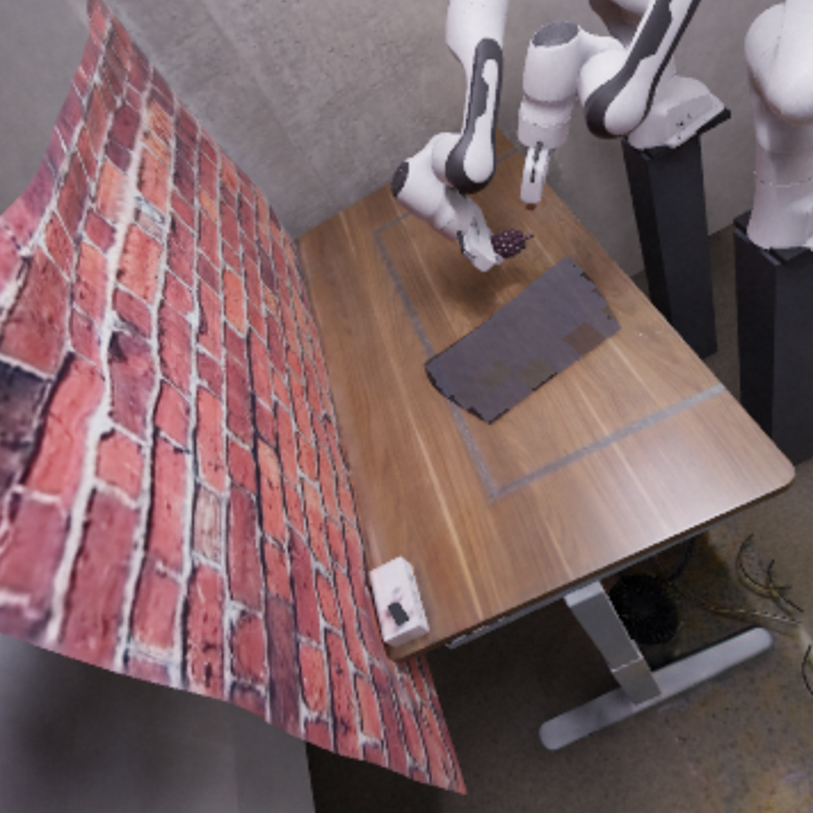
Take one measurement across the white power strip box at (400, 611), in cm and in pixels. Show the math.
Real size ≈ 14.8 cm
Edges: (386, 561), (408, 641)
Apparent size = √((408 − 386)² + (641 − 561)²) = 83 px
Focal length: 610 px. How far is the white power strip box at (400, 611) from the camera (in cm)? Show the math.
Depth = focal length × real size / apparent size = 610 × 14.8 / 83 = 108.8 cm
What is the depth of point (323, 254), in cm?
192.6
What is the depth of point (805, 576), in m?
1.665
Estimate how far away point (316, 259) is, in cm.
192.7
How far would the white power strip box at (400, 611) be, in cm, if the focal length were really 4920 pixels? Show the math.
Depth = focal length × real size / apparent size = 4920 × 14.8 / 83 = 877.3 cm
